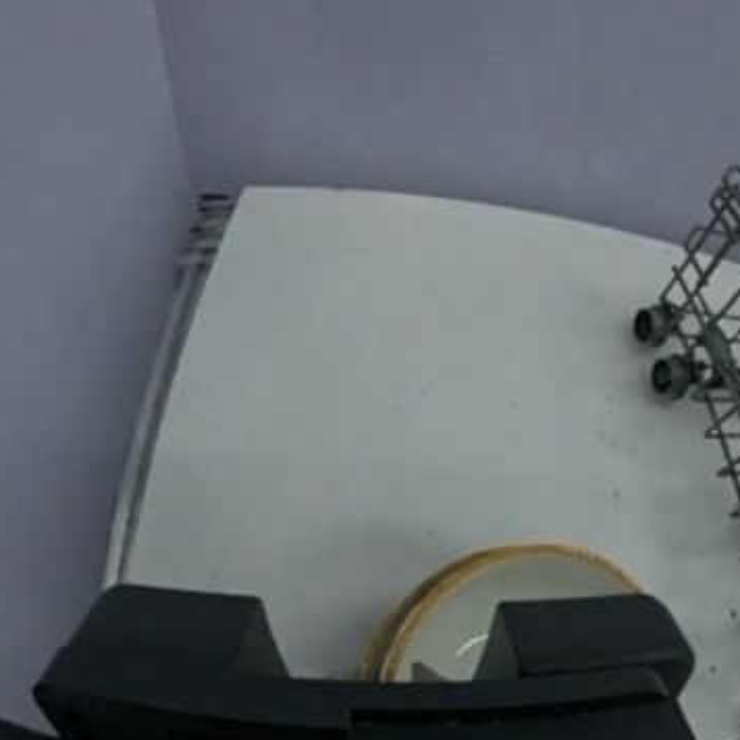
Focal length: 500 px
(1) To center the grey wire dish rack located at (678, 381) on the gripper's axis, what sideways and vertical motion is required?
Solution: Right 20.8 centimetres, up 3.7 centimetres
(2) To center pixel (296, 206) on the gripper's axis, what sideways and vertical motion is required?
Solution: Left 8.5 centimetres, up 15.5 centimetres
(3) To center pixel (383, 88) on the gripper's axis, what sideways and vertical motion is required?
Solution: Left 0.7 centimetres, up 25.4 centimetres
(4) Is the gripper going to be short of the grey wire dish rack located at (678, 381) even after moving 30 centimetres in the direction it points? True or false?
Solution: False
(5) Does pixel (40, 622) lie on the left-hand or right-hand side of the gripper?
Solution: Left
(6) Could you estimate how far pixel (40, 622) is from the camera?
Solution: 22.4 centimetres
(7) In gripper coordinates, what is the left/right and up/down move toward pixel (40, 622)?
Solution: Left 20.5 centimetres, down 5.8 centimetres
